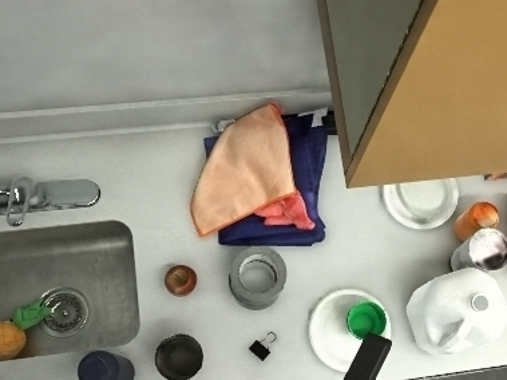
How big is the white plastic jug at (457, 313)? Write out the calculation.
True size ≈ 16.0 cm
Edges: (444, 274), (469, 348)
Apparent size = √((469 − 444)² + (348 − 274)²) = 78 px
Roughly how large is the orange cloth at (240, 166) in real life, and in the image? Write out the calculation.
True size ≈ 21.9 cm
Edges: (195, 189), (288, 144)
Apparent size = √((288 − 195)² + (189 − 144)²) = 103 px
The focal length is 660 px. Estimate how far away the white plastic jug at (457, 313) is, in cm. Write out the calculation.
Distance from the camera = focal length × true size ÷ apparent size = 660 × 16.0 ÷ 78 = 135.4 cm
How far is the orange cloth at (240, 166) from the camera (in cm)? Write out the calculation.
Distance from the camera = focal length × true size ÷ apparent size = 660 × 21.9 ÷ 103 = 140.3 cm
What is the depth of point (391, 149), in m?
0.814
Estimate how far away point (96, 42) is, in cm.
111.8
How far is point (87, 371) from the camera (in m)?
1.120
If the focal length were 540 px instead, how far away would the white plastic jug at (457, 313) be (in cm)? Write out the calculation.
Distance from the camera = focal length × true size ÷ apparent size = 540 × 16.0 ÷ 78 = 110.8 cm
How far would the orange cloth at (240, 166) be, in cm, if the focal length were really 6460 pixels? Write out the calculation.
Distance from the camera = focal length × true size ÷ apparent size = 6460 × 21.9 ÷ 103 = 1373.5 cm
